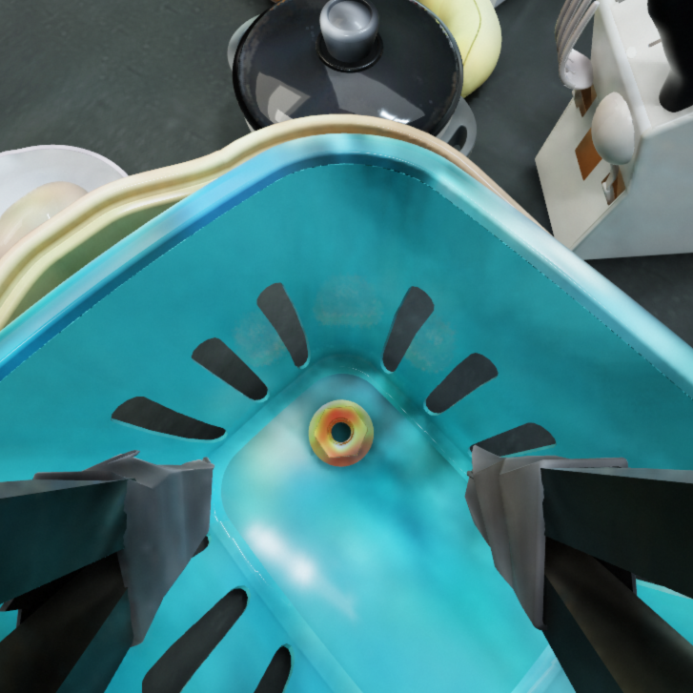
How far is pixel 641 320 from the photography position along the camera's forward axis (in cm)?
9.4

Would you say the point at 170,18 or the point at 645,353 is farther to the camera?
the point at 170,18

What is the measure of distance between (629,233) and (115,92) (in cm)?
33.2

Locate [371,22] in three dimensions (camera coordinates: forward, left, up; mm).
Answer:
(177, -11, 145)

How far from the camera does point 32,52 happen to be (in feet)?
0.923

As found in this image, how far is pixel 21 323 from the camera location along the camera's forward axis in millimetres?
95

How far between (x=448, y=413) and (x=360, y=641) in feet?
0.373

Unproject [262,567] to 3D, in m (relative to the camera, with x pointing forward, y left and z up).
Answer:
(0.197, 0.041, -0.107)

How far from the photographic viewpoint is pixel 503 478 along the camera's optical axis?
0.063m

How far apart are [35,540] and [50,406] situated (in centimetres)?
8.4

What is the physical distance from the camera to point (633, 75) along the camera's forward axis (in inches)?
5.65

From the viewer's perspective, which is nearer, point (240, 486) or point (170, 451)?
point (170, 451)

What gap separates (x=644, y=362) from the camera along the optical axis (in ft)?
0.316

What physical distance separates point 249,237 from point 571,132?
0.631ft

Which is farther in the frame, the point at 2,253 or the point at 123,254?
the point at 2,253

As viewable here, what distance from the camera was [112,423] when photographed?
0.134 metres

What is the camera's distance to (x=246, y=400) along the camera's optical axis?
19.4 cm
